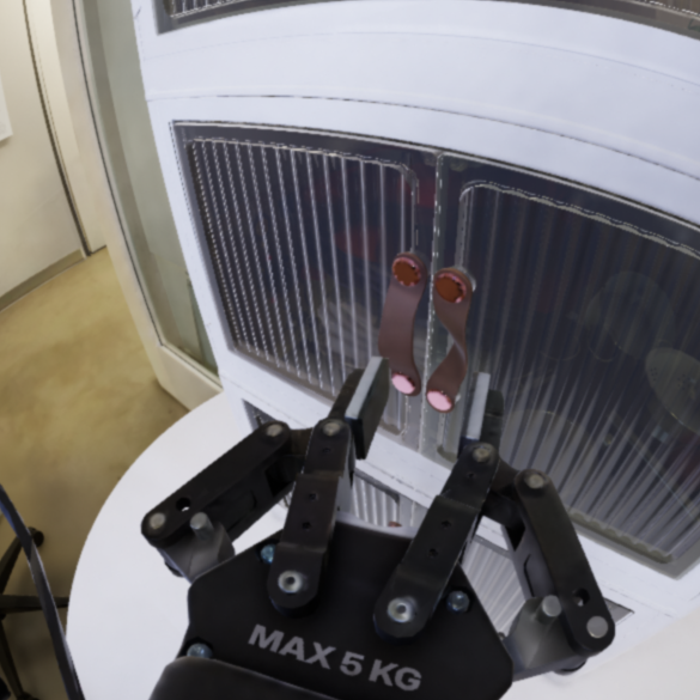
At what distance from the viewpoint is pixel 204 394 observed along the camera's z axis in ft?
4.957

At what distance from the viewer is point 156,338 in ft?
5.157

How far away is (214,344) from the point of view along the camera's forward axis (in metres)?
0.414

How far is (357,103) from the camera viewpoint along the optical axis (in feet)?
0.594

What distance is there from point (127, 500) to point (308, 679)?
2.192ft

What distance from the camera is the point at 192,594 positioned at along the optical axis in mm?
102

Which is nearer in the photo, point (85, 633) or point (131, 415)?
point (85, 633)

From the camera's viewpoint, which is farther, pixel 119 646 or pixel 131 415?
pixel 131 415

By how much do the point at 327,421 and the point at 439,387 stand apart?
0.116 meters

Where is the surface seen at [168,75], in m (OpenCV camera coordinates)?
(-0.118, -0.176, 0.243)

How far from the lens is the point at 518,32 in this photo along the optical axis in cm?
12.4

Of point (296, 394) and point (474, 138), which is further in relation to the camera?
point (296, 394)

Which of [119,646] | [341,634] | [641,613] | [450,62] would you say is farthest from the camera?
[119,646]

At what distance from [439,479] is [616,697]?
41.3 centimetres

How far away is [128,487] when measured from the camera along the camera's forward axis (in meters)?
0.655

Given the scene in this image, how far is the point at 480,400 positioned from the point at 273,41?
0.189 meters

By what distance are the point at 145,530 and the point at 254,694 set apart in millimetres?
69

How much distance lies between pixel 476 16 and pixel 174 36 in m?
0.190

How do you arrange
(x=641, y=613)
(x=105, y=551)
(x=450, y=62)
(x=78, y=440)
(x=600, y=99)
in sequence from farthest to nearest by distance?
(x=78, y=440) > (x=105, y=551) > (x=641, y=613) > (x=450, y=62) > (x=600, y=99)

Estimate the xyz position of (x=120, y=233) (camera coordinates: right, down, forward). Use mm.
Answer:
(-725, -369, 1298)

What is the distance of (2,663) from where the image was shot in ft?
2.771

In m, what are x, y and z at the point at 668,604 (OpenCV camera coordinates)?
(0.215, 0.172, 0.224)

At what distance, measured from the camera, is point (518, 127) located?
145mm
